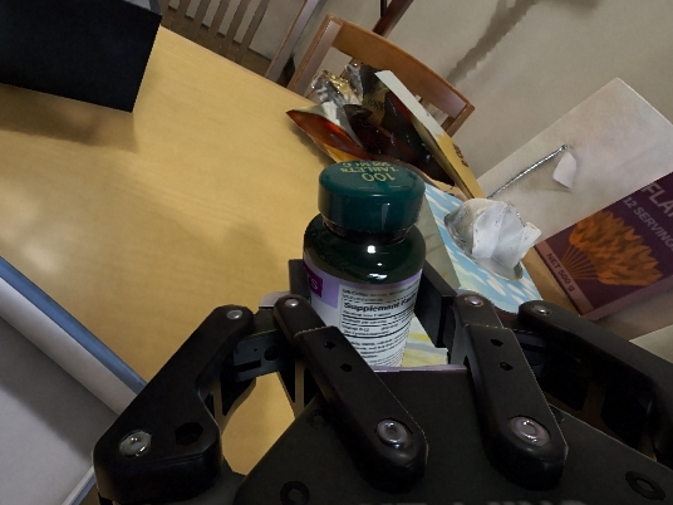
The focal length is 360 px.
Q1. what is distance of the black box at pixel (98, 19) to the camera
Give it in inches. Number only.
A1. 10.2

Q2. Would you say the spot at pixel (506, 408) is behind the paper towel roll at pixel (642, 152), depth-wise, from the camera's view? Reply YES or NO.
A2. NO.

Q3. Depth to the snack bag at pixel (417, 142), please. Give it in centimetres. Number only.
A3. 51.9

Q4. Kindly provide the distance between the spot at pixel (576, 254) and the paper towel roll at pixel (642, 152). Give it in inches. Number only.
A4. 12.3

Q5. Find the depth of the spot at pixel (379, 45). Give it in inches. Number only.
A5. 31.2

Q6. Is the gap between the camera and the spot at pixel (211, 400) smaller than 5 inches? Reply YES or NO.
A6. YES.

